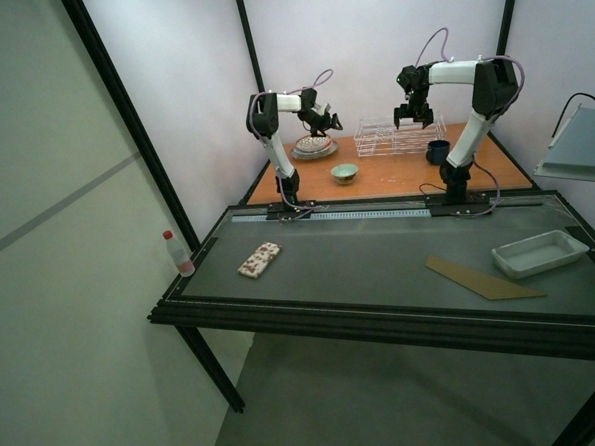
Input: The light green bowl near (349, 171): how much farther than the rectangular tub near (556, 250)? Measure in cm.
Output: 53.3 cm
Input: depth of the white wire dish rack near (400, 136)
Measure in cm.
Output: 133.0 cm
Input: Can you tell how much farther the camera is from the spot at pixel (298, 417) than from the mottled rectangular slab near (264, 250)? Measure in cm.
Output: 26.5 cm
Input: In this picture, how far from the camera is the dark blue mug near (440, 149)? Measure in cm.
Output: 122.6 cm
